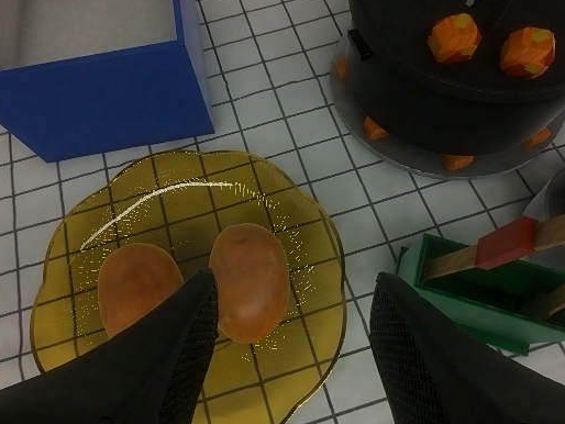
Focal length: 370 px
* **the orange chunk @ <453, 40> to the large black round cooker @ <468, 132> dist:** 0.078 m
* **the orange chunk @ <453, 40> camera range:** 0.270 m
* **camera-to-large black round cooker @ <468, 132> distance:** 0.314 m
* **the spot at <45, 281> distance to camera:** 0.295 m
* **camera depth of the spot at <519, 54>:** 0.265 m
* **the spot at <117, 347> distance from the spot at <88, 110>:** 0.313 m
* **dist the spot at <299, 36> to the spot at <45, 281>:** 0.362 m
